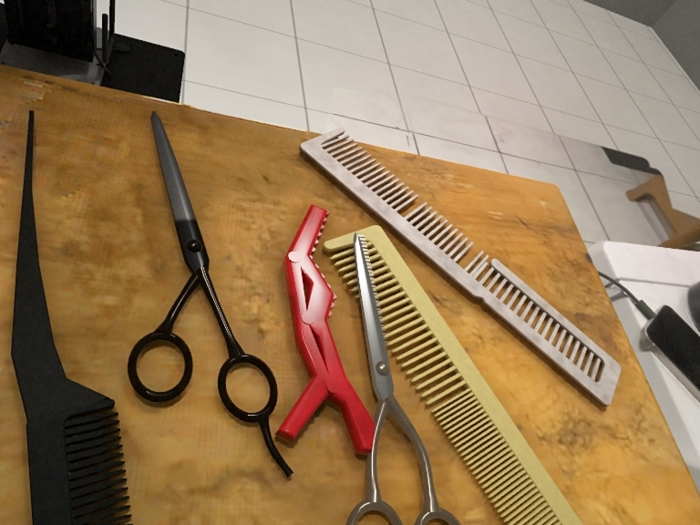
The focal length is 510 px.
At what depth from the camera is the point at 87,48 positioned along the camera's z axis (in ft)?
3.174

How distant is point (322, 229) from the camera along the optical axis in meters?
0.251

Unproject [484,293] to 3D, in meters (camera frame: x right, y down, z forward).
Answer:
(0.070, 0.016, 0.268)

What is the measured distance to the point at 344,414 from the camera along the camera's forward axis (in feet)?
0.665

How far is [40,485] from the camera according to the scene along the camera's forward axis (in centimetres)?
15.4

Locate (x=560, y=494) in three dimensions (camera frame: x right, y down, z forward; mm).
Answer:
(89, 99, 219)

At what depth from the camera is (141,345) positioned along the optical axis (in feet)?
0.615

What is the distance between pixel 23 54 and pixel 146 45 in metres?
0.250

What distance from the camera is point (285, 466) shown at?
0.604 ft

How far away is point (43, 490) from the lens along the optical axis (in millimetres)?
154

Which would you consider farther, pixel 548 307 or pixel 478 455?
pixel 548 307

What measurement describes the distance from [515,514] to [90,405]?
0.166 m

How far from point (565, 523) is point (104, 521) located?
175 millimetres

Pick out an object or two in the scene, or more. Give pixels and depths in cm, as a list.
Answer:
- black scissors (183, 210): 22.8 cm
- white comb (430, 250): 27.2 cm
- red hair clip (313, 316): 21.6 cm
- black phone (669, 334): 54.6 cm
- yellow comb (483, 396): 23.2 cm
- silver thinning shears (376, 364): 21.7 cm

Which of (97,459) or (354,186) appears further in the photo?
(354,186)

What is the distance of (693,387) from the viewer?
0.516 meters

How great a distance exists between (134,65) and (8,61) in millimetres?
227

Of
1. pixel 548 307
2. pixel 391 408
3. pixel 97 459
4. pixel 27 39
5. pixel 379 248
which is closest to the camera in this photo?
pixel 97 459
